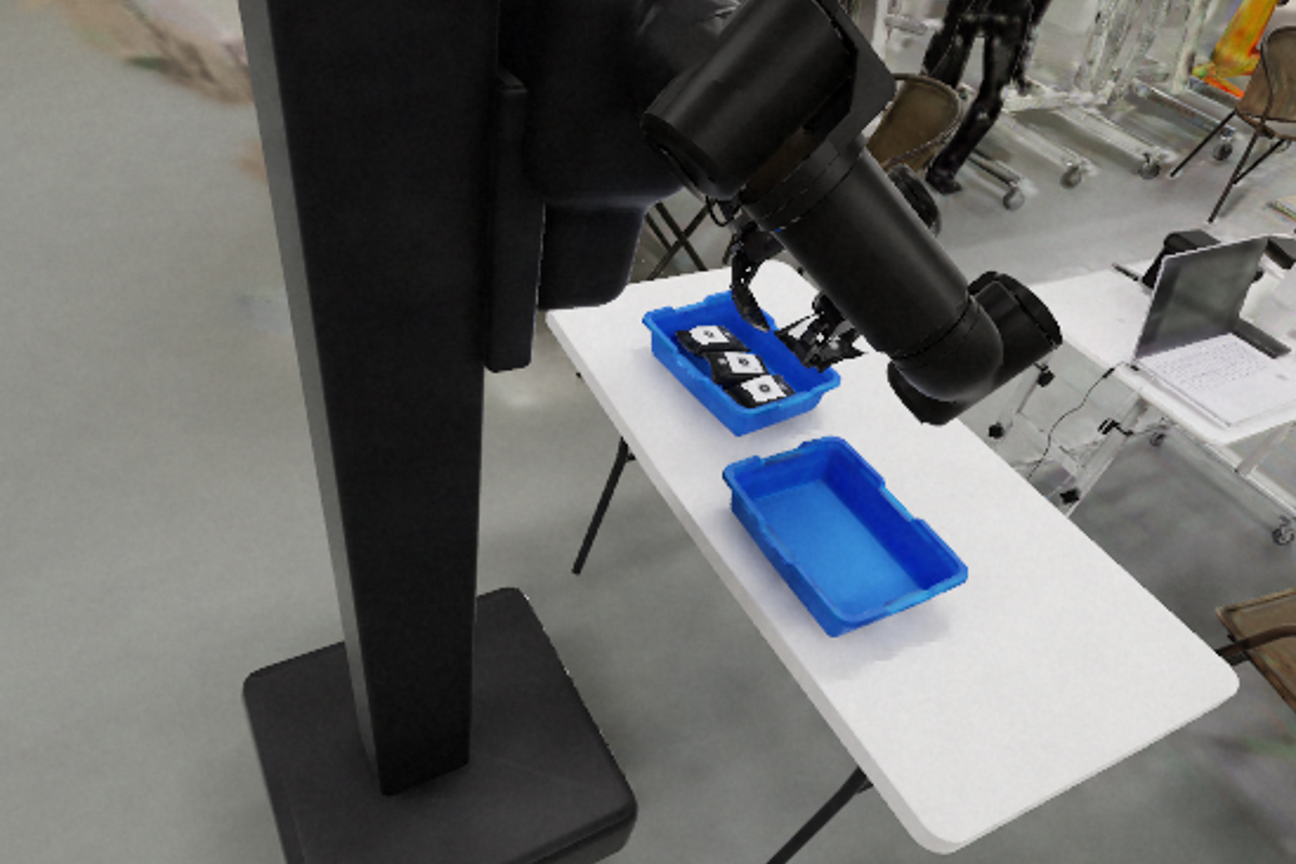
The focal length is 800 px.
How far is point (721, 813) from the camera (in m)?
1.725
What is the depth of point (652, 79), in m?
0.575
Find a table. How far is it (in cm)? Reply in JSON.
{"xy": [1098, 319], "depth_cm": 190.1}
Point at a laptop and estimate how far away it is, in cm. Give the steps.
Position in the image: (1212, 308)
Opposite edges: (1185, 252), (1239, 422)
Size in pixels = √((1239 − 1185)² + (422 − 252)²) = 178 px
Physical size ≈ 37.2 cm
Depth = focal length × physical size ÷ size in pixels = 800 × 37.2 ÷ 178 = 167.2 cm
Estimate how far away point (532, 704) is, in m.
1.550
